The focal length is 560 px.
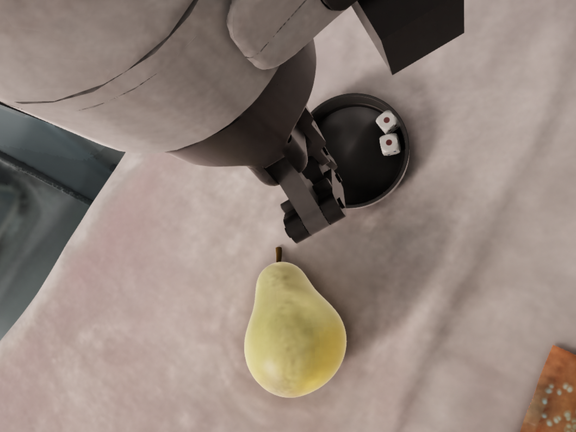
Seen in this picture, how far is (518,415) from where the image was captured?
35.0 centimetres

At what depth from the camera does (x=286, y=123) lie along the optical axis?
19.7 centimetres

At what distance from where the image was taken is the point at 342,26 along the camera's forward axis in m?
0.42

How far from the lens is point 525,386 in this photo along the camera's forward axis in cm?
35.1

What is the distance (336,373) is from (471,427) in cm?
9.4

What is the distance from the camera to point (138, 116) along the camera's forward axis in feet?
0.45

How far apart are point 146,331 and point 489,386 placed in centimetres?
25.5

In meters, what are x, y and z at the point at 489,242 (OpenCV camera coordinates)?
(0.133, 0.017, 0.364)

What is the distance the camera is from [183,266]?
43.5 cm

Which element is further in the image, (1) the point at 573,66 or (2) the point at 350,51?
(2) the point at 350,51

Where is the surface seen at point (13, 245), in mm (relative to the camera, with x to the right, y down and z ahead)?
(-332, 36, 687)

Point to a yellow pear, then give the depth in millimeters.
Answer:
[276,333], 340 millimeters

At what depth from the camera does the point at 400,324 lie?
1.246 feet

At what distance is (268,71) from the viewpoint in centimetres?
15.4

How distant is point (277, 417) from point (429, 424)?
105 millimetres

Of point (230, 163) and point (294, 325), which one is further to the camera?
point (294, 325)

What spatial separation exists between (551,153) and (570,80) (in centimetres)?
5.0
